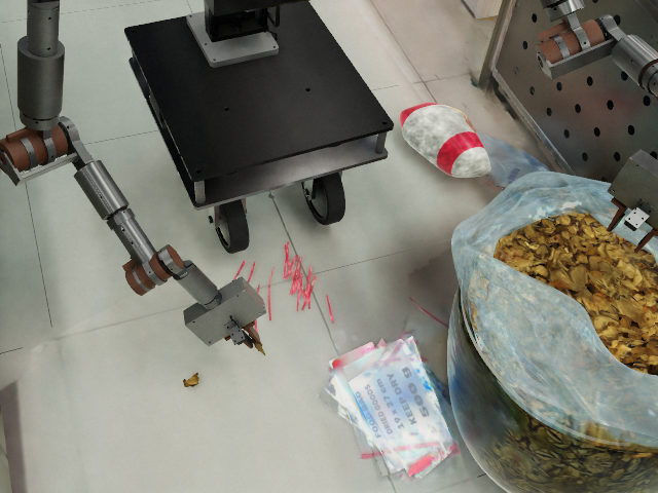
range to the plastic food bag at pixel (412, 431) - 5.5ft
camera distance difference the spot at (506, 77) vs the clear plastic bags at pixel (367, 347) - 1.5ft
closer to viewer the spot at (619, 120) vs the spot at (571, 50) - The spot at (571, 50)
